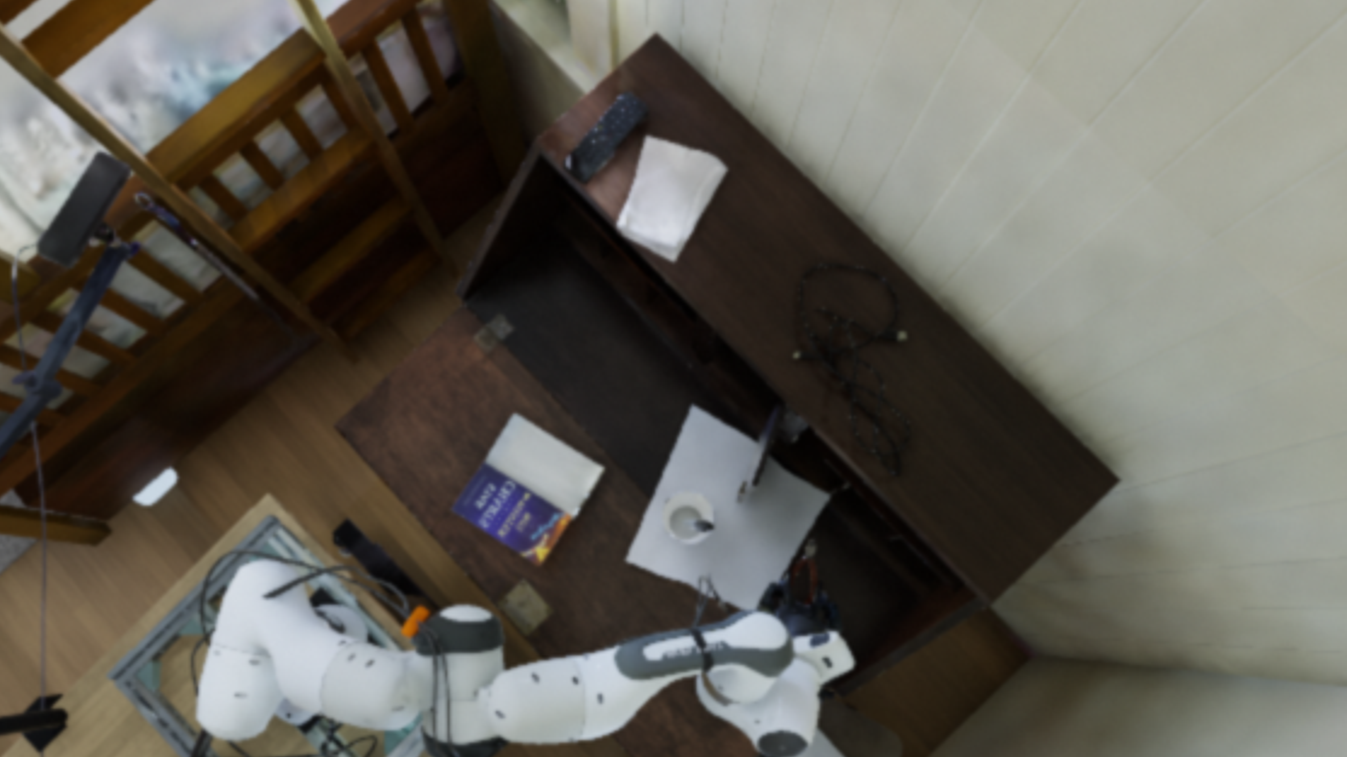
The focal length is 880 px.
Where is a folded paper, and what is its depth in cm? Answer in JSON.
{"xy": [656, 192], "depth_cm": 138.0}
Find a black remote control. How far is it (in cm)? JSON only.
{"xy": [603, 139], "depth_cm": 137.1}
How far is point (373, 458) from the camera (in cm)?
162.8
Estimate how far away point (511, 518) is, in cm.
155.5
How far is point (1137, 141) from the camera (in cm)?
86.8
